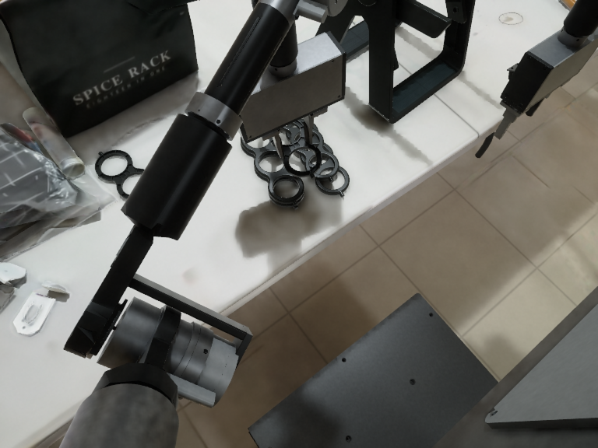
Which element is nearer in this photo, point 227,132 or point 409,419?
point 227,132

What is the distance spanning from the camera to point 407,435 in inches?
34.91

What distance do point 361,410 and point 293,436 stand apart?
0.506 feet

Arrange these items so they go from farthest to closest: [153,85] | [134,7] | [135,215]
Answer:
[153,85] > [134,7] > [135,215]

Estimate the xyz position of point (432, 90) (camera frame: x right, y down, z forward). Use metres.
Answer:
(0.259, -0.259, 0.817)

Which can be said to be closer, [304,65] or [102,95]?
[304,65]

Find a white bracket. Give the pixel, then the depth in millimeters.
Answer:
[40, 309], 596 millimeters

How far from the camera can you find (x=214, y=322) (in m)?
0.366

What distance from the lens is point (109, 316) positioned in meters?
0.330

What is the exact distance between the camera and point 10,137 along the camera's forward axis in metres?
0.632

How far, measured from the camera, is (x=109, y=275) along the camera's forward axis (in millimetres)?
332

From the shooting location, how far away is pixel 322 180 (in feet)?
2.336

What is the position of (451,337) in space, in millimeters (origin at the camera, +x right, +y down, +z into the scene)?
(357, 266, 985)

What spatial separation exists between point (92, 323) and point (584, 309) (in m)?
0.379

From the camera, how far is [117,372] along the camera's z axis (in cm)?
28.7

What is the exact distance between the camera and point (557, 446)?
0.571 feet

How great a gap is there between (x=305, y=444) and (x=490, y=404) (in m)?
0.681

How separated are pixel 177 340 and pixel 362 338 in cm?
69.1
